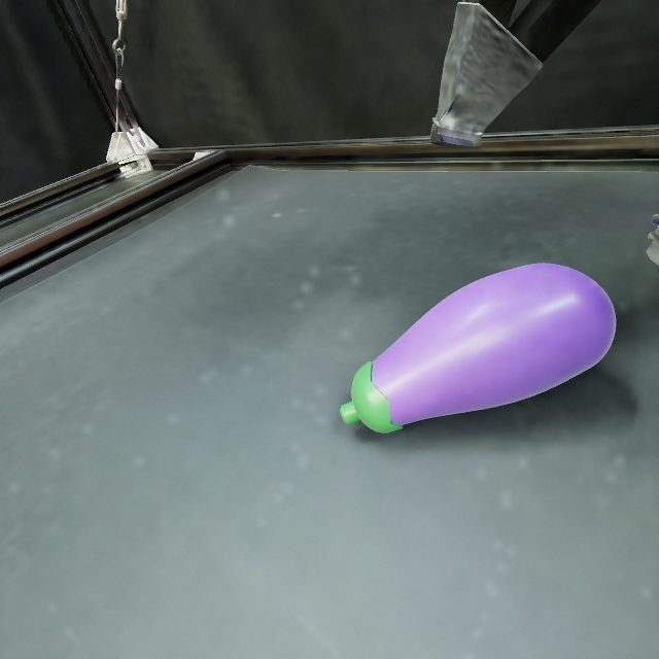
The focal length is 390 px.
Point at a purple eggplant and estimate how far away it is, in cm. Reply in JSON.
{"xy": [503, 317], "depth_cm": 9.7}
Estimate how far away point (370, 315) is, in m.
0.17
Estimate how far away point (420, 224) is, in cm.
22.2
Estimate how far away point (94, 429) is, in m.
0.14
